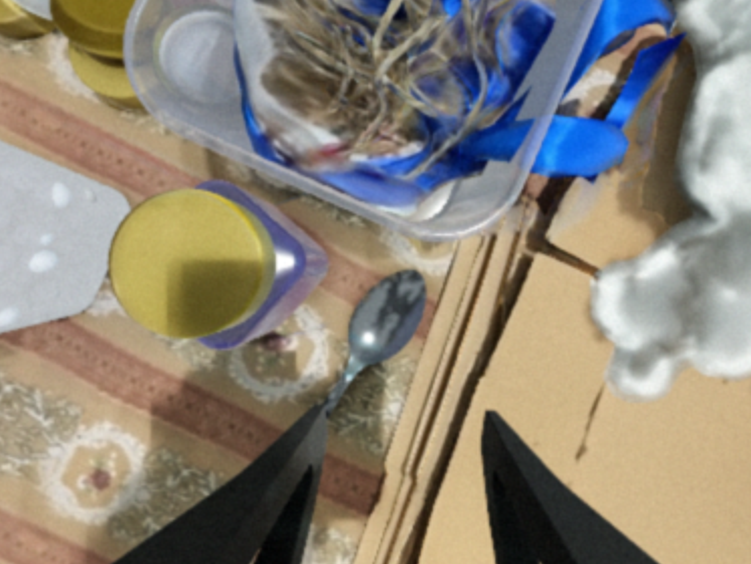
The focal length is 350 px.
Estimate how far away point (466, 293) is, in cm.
21.9
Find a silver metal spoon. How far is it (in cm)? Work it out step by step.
Pixel: (401, 309)
Opposite edges: (349, 322), (386, 359)
Span in the image = √((386 − 349)² + (359 − 322)²) = 52 px
Real span ≈ 3.2 cm
Distance = focal length × real span / span in the image = 350 × 3.2 / 52 = 21.5 cm
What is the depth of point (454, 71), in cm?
16.5
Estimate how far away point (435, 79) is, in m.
0.159
